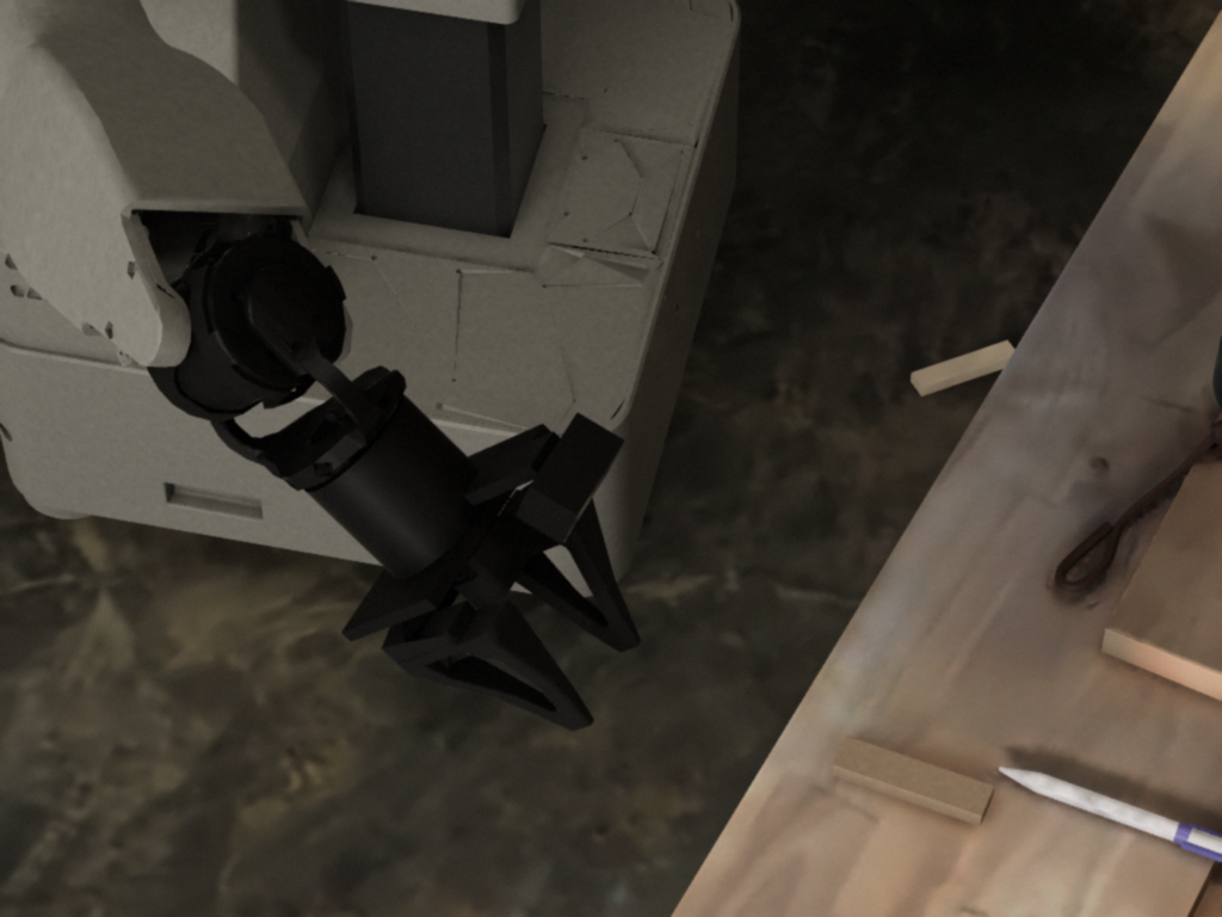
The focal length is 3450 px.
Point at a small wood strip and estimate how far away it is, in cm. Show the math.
Location: (955, 795)
Edge pixels: (838, 754), (989, 806)
Apparent size = √((989 - 838)² + (806 - 754)²) = 160 px
Physical size ≈ 7.1 cm
Depth = focal length × physical size / apparent size = 3450 × 7.1 / 160 = 153.1 cm
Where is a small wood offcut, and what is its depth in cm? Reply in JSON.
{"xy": [930, 377], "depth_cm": 281.2}
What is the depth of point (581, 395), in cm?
250.4
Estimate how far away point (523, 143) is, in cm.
259.4
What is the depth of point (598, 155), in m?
2.654
